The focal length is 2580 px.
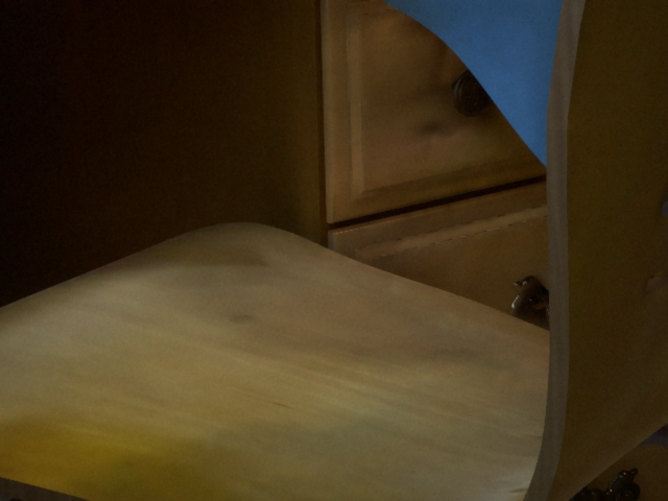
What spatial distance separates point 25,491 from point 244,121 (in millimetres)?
489

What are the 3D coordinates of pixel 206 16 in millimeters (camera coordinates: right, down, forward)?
(-82, -151, 1658)

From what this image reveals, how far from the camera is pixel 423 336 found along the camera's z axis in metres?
1.435

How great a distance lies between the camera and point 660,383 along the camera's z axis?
46.77 inches

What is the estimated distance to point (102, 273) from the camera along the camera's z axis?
148.7cm

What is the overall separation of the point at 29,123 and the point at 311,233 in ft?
1.332

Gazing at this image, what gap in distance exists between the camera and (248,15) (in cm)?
161.0

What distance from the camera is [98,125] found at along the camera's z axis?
6.000 feet

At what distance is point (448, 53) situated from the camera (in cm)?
157.8

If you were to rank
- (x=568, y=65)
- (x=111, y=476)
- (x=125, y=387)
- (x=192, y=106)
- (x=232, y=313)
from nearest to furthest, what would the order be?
1. (x=568, y=65)
2. (x=111, y=476)
3. (x=125, y=387)
4. (x=232, y=313)
5. (x=192, y=106)

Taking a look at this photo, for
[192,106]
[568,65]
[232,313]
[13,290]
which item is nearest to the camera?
[568,65]

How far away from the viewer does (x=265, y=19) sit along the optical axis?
159.3 cm

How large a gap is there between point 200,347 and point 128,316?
0.181ft

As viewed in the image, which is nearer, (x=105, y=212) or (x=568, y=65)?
(x=568, y=65)

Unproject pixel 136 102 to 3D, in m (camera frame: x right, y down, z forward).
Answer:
(-0.136, -0.101, 1.770)

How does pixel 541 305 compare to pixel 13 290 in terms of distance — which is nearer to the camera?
pixel 541 305

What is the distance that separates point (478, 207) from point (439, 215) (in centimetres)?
2.9

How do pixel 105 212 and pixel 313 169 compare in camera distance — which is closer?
pixel 313 169

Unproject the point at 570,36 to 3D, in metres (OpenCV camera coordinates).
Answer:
(0.093, -0.084, 1.012)

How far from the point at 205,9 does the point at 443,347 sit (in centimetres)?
34.5

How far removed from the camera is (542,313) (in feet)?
5.502

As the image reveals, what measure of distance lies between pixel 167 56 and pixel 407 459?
538mm

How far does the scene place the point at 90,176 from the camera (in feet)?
6.095
